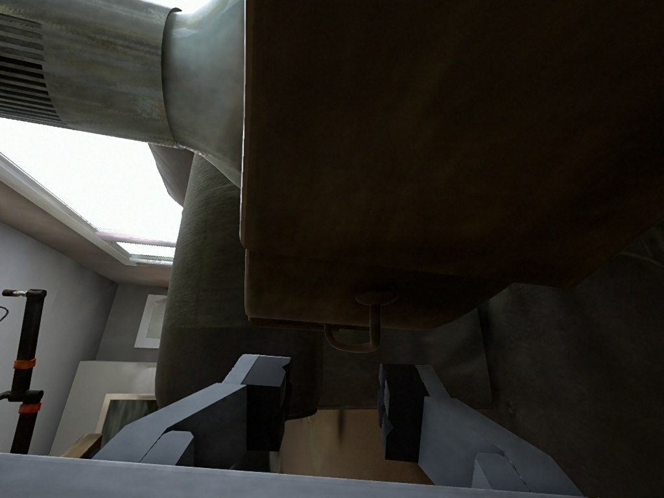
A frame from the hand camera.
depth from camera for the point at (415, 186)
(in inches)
It's 2.4 in away.
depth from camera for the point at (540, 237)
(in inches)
It's 3.0 in away.
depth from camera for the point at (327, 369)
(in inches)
It's 21.6 in away.
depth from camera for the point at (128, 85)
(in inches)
It's 11.0 in away.
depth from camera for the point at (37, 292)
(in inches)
It's 26.5 in away.
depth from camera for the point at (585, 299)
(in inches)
It's 18.7 in away.
